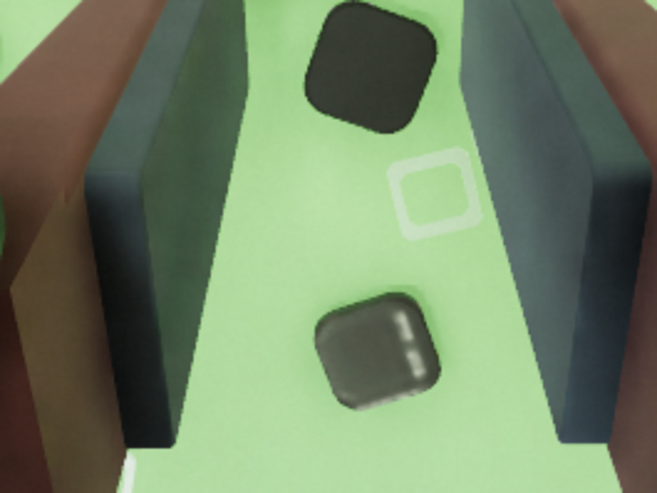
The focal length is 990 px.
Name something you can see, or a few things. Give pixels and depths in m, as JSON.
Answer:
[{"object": "black keycap", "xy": [350, 53], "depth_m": 0.124}]

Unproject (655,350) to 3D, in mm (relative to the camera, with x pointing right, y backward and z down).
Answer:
(17, -51, 5)

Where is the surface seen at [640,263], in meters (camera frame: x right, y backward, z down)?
(0.017, -0.054, 0.001)

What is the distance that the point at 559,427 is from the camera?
61 millimetres

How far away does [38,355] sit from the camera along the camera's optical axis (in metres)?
0.04

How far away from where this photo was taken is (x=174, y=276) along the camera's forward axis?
0.203ft

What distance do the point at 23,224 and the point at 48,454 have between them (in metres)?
0.01

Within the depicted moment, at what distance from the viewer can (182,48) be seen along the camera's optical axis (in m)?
0.07

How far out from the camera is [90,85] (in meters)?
0.06

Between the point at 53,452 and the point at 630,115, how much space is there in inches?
1.41

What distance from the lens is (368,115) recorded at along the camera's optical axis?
0.13 metres

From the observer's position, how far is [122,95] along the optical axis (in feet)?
0.20

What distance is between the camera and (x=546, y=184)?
6.4cm
